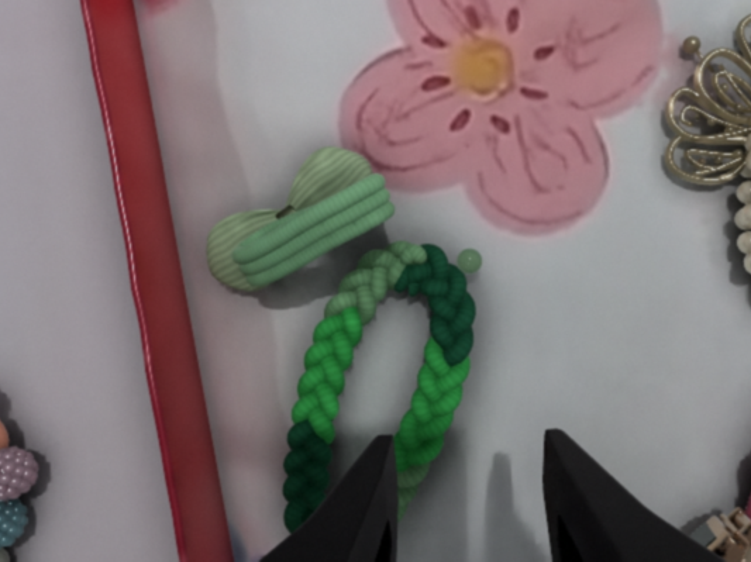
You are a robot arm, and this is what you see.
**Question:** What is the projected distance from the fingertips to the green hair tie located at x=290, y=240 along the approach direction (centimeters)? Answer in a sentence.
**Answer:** Moving straight along its axis, the tool tip reaches the level of the green hair tie located at x=290, y=240 after 3.8 cm.

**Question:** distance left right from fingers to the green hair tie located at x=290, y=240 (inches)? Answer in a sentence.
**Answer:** For the fingers to line up with the green hair tie located at x=290, y=240, the hand should shift 1.5 in to the left.

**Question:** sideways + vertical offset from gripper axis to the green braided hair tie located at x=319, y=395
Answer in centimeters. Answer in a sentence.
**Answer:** To line the gripper up with the green braided hair tie located at x=319, y=395 in its own frame, it should move 3.6 cm to the left and 1.5 cm down.

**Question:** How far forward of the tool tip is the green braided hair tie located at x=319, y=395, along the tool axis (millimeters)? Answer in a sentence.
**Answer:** Along the tool axis, the green braided hair tie located at x=319, y=395 sits beyond the tool tip by 39 mm.

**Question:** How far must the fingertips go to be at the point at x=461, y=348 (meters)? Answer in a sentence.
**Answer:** The point at x=461, y=348 lies roughly 0.042 m from the fingertips.

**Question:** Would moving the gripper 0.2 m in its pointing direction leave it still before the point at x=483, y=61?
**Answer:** no

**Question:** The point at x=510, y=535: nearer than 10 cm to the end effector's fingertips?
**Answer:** yes

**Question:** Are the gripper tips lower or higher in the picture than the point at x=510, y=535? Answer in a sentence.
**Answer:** In the picture, the gripper tips appear higher than the point at x=510, y=535.

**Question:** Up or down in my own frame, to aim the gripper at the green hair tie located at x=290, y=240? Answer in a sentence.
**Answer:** To aim directly at the green hair tie located at x=290, y=240, the end effector must shift, in its own frame, up.

